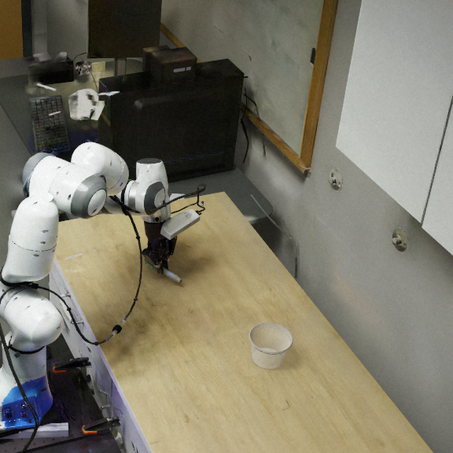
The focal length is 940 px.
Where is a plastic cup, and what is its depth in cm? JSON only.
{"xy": [272, 341], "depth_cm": 255.4}
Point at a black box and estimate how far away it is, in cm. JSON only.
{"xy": [66, 71], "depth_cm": 412.4}
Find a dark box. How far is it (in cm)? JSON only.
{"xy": [162, 66], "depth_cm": 324.5}
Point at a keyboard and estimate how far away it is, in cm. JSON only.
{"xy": [48, 134], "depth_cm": 374.8}
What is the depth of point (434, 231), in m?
2.224
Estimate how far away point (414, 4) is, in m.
2.116
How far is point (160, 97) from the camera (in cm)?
329.6
